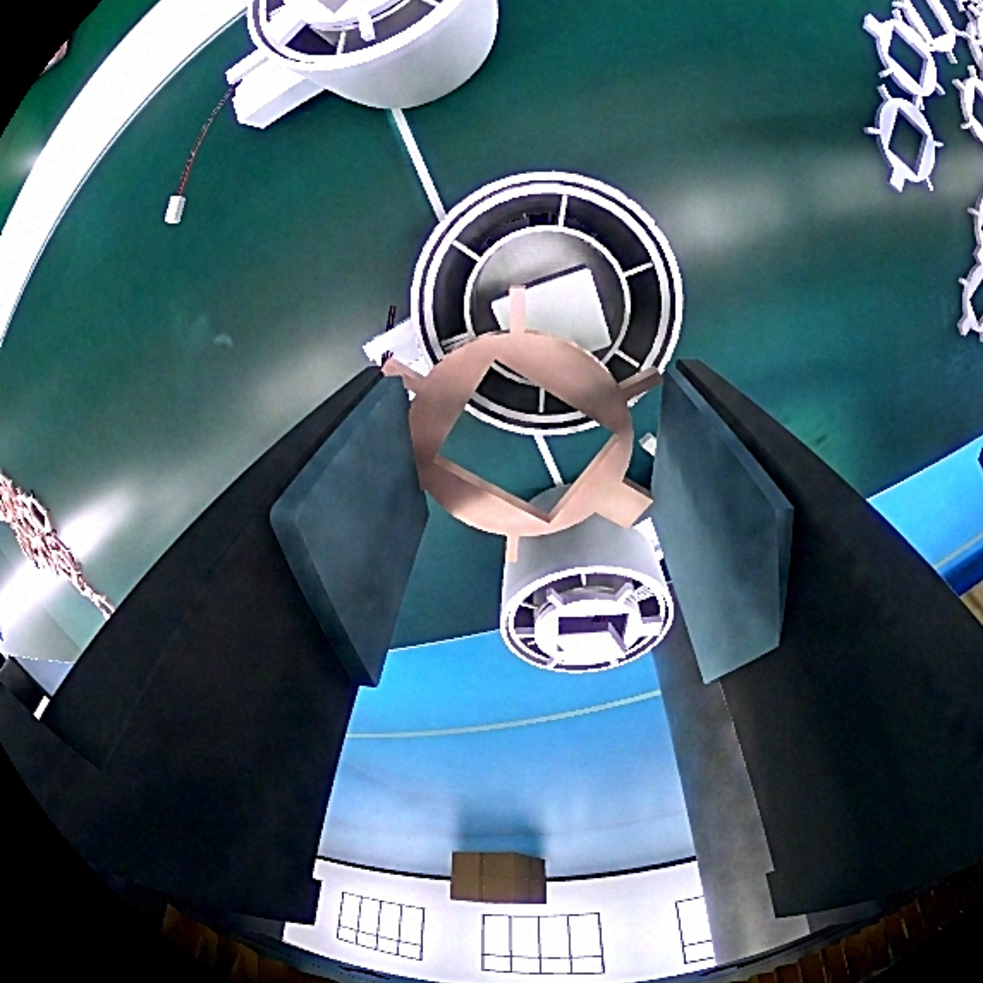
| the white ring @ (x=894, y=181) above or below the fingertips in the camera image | above |
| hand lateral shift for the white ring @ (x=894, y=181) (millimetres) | right: 145 |
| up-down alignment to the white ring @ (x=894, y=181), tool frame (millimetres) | up: 76 |
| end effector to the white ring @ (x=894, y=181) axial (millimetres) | 81 |
